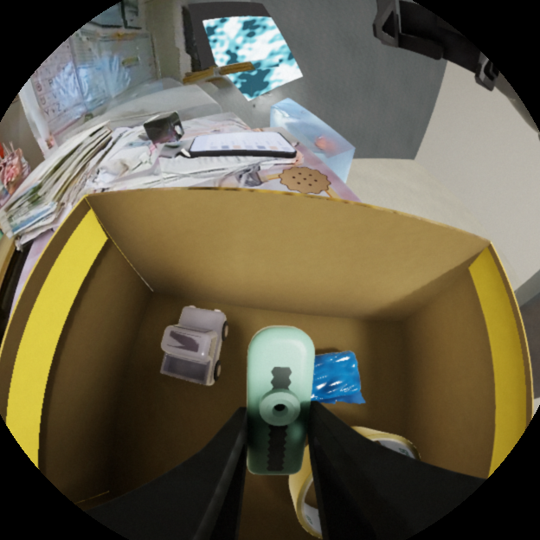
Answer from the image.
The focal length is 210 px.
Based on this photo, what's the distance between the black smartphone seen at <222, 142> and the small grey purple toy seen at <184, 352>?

32.2 cm

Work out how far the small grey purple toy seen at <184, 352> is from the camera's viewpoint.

11.2 cm

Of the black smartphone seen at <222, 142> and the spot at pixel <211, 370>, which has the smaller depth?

The spot at pixel <211, 370>

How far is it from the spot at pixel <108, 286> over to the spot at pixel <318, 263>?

13.6 cm

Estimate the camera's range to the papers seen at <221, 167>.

26.6 cm

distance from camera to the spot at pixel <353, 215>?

7.8 cm

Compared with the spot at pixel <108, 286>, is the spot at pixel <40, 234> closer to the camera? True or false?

False

